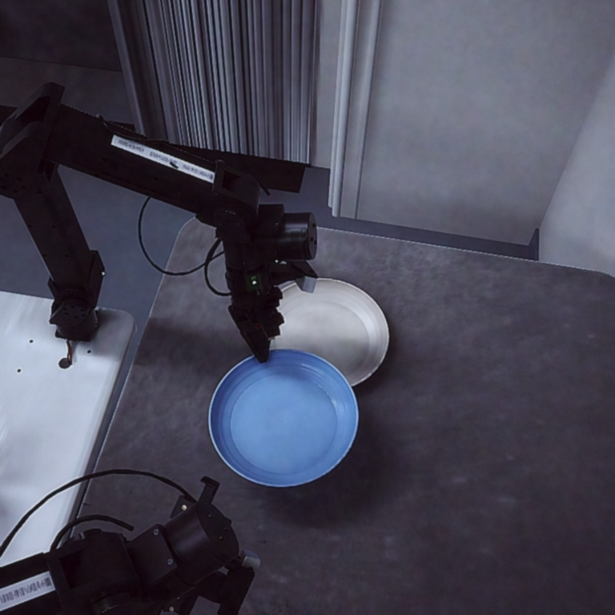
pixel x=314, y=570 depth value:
103.8 cm
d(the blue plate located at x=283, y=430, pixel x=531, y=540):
36.3 cm
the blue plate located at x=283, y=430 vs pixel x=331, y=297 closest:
the blue plate located at x=283, y=430
